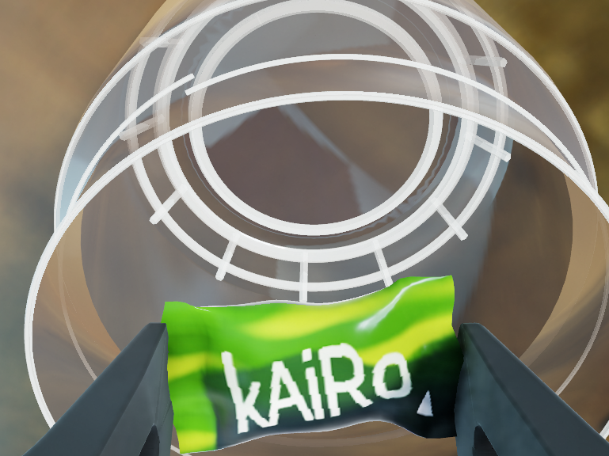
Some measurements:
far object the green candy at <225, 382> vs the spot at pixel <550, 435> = green candy at <225, 382>
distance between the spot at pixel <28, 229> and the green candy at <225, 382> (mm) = 104
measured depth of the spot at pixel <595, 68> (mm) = 159
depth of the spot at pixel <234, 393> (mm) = 100
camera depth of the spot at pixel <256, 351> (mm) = 97
